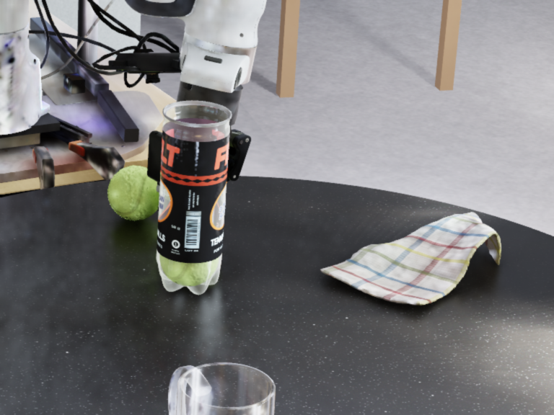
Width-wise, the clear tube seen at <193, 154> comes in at 0.07 metres.
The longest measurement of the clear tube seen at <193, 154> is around 0.21 metres.
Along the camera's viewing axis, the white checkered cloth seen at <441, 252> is 2.20 metres out.
